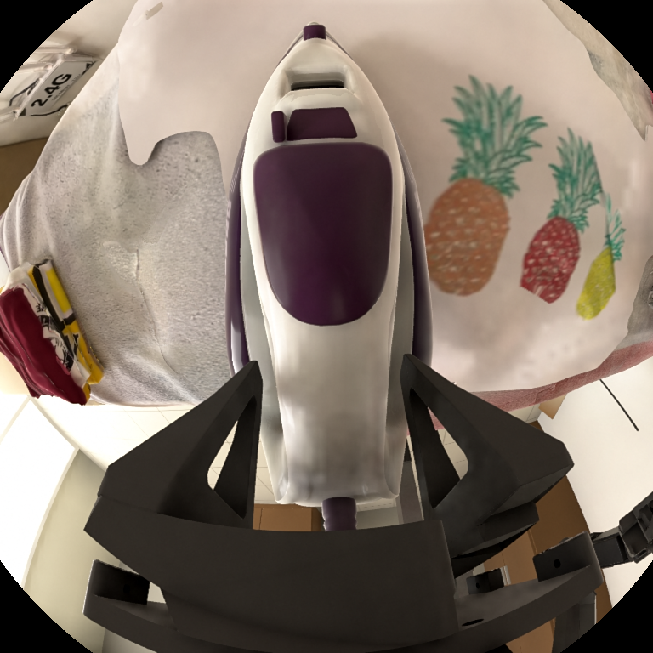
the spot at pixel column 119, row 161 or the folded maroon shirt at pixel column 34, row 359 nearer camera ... the spot at pixel column 119, row 161
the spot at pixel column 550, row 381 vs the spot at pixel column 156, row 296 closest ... the spot at pixel column 156, row 296
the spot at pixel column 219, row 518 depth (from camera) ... 0.060 m
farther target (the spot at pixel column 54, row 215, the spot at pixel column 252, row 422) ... the spot at pixel column 54, row 215
